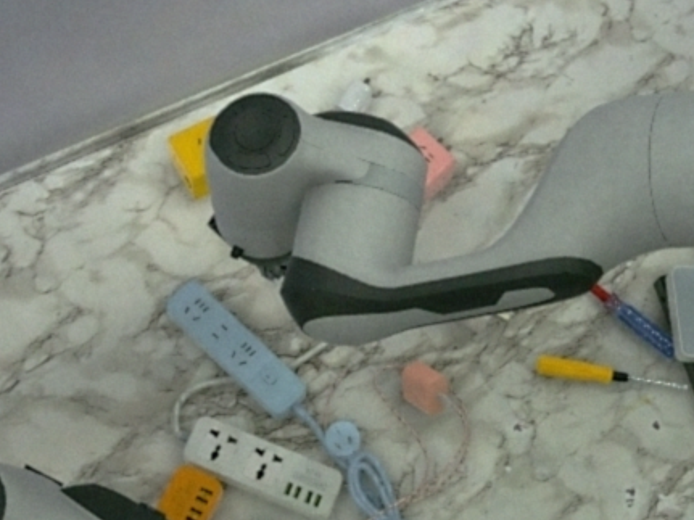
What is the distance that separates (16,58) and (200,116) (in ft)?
0.82

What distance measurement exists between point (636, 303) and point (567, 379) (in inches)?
4.88

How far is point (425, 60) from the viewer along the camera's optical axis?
4.587ft

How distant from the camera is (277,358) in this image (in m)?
1.22

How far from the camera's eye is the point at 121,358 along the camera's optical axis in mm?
1242

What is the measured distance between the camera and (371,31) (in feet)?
4.73

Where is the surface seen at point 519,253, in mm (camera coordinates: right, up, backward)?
(122, 5, -820)

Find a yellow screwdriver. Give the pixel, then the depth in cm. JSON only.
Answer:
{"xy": [572, 371], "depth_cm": 125.1}

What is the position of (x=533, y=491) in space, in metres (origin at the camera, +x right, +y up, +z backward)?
(0.196, -0.243, -1.219)

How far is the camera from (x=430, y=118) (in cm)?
137.0

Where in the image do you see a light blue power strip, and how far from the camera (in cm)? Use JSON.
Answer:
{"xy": [206, 311], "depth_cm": 123.5}

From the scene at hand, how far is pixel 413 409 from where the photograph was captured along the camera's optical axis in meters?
1.24

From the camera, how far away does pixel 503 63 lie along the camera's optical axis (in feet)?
4.61

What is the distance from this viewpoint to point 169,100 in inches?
53.83
